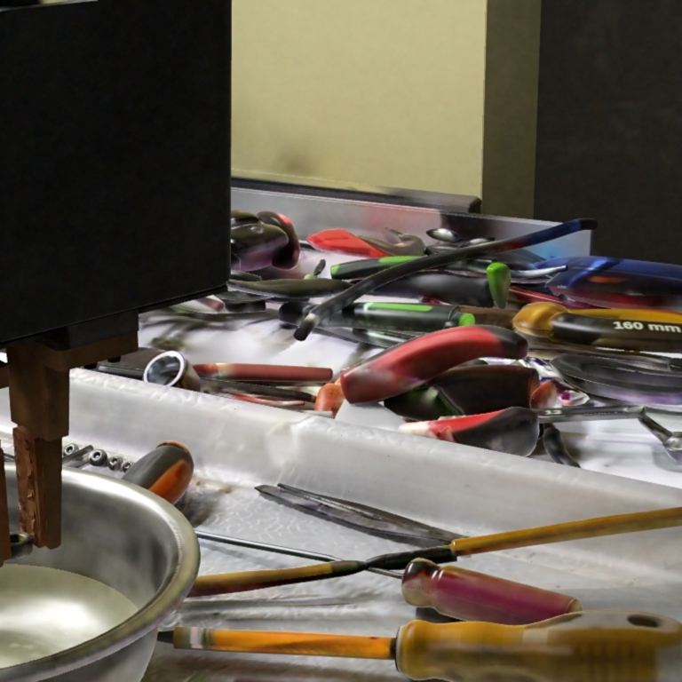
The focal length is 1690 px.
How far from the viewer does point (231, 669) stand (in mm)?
513

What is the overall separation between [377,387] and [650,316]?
0.552 ft

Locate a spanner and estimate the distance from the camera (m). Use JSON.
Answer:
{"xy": [569, 414], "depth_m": 0.667}

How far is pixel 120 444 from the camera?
2.182 feet

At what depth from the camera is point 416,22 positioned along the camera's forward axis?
3.014 feet

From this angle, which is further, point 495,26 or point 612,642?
point 495,26

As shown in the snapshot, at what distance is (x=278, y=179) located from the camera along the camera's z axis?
0.967 meters

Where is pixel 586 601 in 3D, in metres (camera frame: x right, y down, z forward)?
(0.080, 0.085, 0.553)

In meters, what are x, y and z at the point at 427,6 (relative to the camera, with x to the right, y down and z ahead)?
(0.047, -0.181, 0.914)

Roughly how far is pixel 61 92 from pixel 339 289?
1.292ft

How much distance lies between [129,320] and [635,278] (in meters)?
0.394

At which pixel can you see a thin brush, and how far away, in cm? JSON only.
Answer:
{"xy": [327, 569], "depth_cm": 55.3}

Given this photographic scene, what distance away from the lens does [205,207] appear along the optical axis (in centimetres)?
48.1

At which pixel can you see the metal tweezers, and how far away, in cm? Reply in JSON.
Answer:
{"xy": [429, 531], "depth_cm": 59.0}

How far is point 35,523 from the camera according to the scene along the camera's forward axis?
0.493 meters

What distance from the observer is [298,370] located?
2.446 feet

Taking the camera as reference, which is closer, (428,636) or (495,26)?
(428,636)

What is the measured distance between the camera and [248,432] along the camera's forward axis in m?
0.642

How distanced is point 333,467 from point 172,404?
0.075 meters

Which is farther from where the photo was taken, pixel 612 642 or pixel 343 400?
pixel 343 400
